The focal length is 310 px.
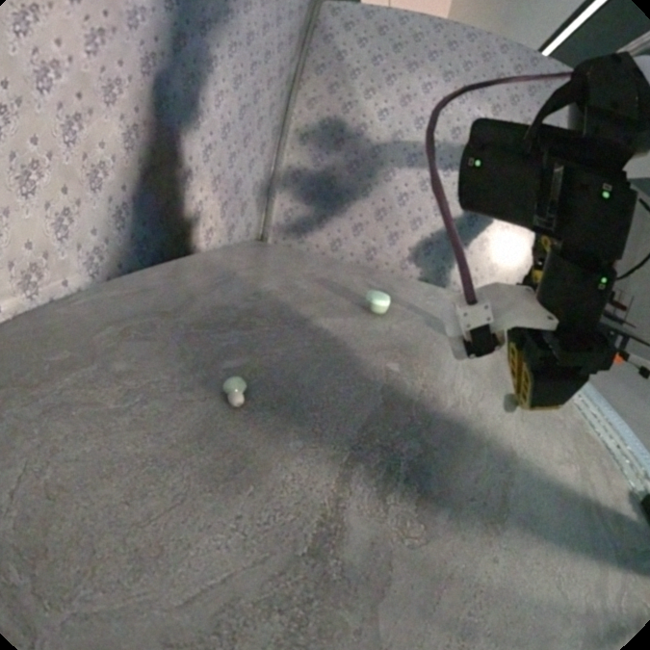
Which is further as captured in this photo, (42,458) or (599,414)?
(599,414)

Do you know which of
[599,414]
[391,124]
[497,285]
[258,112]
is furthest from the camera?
[391,124]

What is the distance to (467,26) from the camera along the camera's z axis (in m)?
0.596

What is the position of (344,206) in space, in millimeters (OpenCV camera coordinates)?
(62, -372, 918)

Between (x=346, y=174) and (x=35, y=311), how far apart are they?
0.878 metres

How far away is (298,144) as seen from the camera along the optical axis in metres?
0.869

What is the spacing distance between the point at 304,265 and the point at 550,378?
61.9cm

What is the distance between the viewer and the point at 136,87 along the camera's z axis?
303 millimetres

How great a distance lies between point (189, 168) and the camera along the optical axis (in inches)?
20.46

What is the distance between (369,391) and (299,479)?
0.431 ft

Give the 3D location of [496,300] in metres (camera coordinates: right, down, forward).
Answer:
(0.122, -0.017, 0.195)

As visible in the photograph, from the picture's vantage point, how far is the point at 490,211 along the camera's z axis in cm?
17.9

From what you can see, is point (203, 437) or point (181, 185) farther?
point (181, 185)

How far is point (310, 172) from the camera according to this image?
2.943 ft

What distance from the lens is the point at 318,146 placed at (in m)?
0.862

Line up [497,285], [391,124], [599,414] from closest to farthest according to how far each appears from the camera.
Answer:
[497,285]
[599,414]
[391,124]

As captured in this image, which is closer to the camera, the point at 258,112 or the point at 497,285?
the point at 497,285

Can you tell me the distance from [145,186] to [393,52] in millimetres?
867

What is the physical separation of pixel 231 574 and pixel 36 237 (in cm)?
41.1

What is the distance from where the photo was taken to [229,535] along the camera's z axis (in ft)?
0.431

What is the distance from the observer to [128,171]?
1.222 feet

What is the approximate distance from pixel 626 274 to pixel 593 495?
0.201 meters

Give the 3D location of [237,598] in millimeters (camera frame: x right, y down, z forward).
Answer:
(-40, 128, 99)
